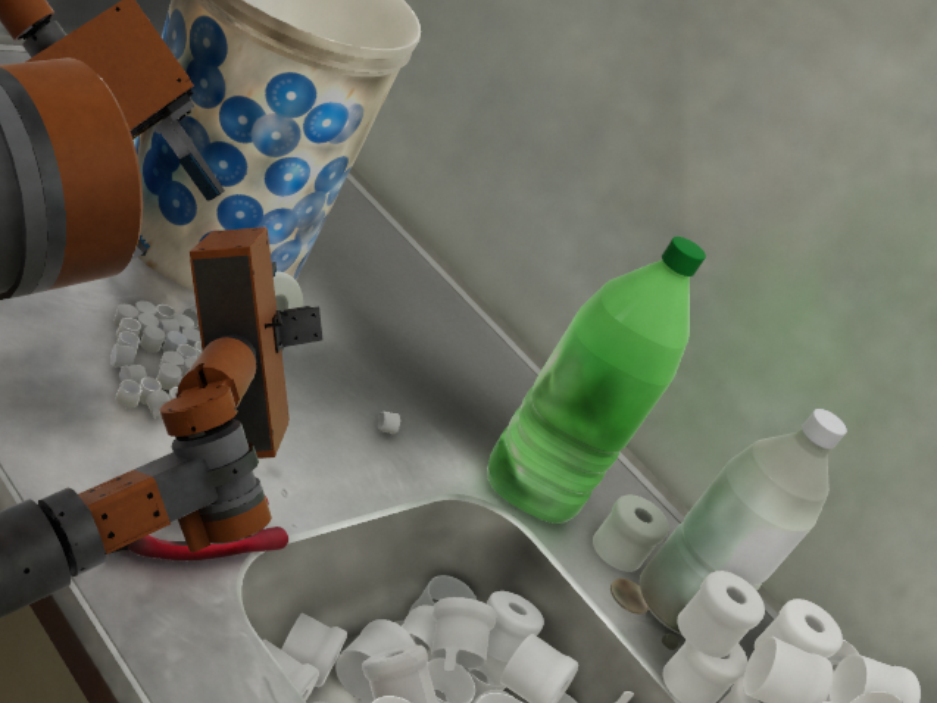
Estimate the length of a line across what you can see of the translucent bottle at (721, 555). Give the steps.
Actual span ≈ 22.1 cm
Edge pixels: (665, 626), (812, 442)
Span in pixels = sqrt((812 - 665)^2 + (626 - 442)^2) = 236 px
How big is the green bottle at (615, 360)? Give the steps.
Actual span ≈ 27.1 cm
Edge pixels: (523, 510), (672, 270)
Span in pixels = sqrt((672 - 523)^2 + (510 - 270)^2) = 282 px
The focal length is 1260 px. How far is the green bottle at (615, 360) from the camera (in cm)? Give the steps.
Depth = focal length * actual span / span in pixels = 1260 * 27.1 / 282 = 121.1 cm
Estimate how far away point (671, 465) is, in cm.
134.8
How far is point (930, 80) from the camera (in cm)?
108.8
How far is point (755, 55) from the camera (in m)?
1.20
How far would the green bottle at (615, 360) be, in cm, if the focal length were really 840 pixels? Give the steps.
Depth = focal length * actual span / span in pixels = 840 * 27.1 / 282 = 80.7 cm
